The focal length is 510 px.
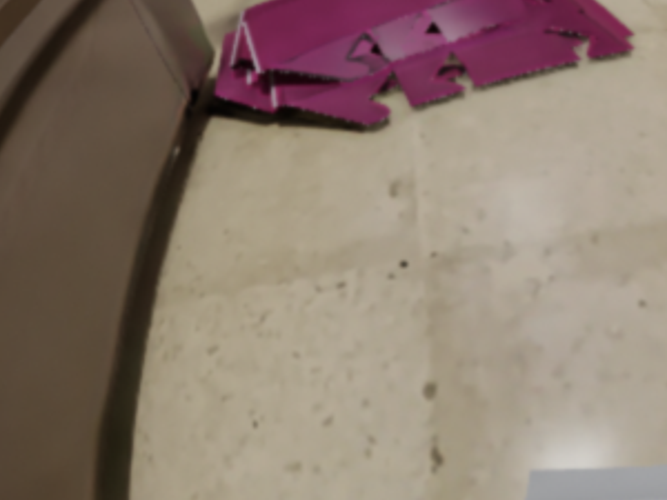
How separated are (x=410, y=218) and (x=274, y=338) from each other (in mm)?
162

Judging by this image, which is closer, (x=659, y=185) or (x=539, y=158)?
(x=659, y=185)

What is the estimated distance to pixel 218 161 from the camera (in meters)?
0.629

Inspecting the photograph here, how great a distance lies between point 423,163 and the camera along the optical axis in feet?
1.659

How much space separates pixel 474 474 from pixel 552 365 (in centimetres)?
10.0

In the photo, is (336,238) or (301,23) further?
(301,23)

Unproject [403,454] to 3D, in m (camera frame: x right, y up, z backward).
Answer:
(0.047, -0.147, -0.347)

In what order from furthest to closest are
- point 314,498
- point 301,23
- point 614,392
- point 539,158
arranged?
point 301,23 → point 539,158 → point 314,498 → point 614,392

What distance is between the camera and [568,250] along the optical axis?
39.5 cm

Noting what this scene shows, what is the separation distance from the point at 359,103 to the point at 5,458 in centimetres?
48.6

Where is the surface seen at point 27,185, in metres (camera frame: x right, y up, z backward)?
(-0.248, 0.062, -0.369)

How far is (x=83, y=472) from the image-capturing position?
14.27 inches

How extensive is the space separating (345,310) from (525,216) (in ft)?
0.579

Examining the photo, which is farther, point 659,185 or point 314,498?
point 659,185

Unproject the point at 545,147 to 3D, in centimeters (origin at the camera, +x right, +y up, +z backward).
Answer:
(20.1, 10.6, -46.8)

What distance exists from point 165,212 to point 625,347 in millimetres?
519

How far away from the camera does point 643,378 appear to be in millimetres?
311

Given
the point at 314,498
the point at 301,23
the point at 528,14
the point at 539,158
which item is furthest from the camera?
the point at 301,23

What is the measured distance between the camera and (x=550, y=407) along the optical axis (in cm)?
32.6

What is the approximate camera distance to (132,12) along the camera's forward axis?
0.517 metres

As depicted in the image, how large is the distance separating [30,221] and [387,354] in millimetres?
311

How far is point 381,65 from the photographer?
1.989 ft

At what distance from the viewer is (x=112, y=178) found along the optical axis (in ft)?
1.566
